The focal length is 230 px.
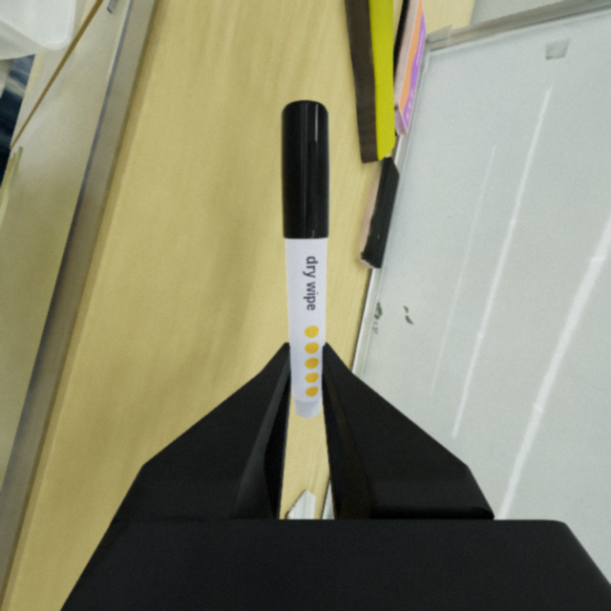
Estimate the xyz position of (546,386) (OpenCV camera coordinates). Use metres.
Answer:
(0.259, 0.087, 0.249)

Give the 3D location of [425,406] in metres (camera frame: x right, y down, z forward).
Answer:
(0.154, 0.129, 0.298)

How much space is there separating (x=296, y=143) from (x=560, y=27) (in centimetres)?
42.8

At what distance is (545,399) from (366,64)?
0.375 meters

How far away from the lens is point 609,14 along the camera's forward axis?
242 mm

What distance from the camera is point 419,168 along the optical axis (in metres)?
0.314

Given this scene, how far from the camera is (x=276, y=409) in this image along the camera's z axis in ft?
0.232

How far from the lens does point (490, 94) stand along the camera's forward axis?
28.4 cm

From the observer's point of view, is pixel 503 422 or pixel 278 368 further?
pixel 503 422

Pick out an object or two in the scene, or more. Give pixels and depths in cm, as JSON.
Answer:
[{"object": "white marker", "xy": [306, 310], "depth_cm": 9.4}, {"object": "yellow green eraser", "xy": [379, 105], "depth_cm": 21.8}, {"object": "black marker cap", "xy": [306, 115], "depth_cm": 7.2}, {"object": "black felt eraser", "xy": [372, 243], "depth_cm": 27.3}]

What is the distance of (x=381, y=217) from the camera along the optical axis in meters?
0.280

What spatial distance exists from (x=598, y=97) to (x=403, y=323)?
30.6 centimetres

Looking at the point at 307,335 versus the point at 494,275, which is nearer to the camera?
the point at 307,335

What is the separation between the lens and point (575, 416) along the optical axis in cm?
23.9

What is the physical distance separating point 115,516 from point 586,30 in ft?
1.682

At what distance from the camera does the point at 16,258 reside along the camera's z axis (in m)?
0.232

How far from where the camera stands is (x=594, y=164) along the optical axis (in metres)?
0.242

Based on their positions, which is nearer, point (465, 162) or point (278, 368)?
point (278, 368)
